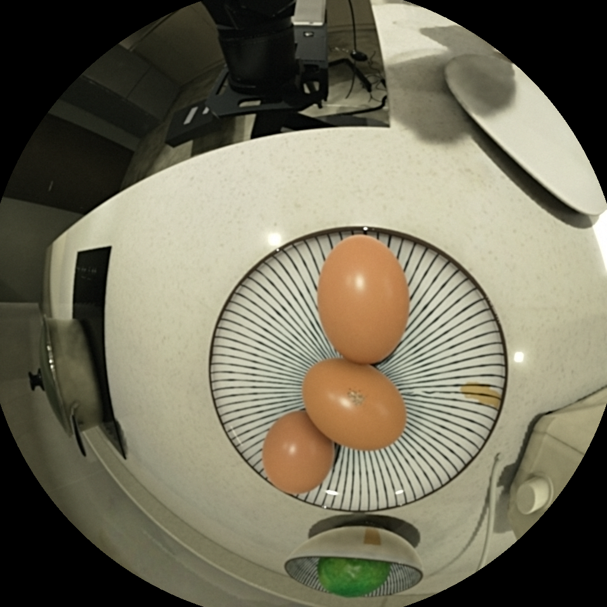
distance from the pot at [70, 355] to the brown egg at [348, 420]: 461 millimeters
the pot at [70, 355]/the brown egg at [348, 420] closer to camera: the brown egg
the small striped container at [349, 544] distance from lens: 83 millimeters
depth at the surface at [363, 208]: 132 millimeters
estimated depth of the surface at [366, 467]: 114 millimeters
which farther the surface at [82, 404] or the surface at [76, 246]: the surface at [76, 246]
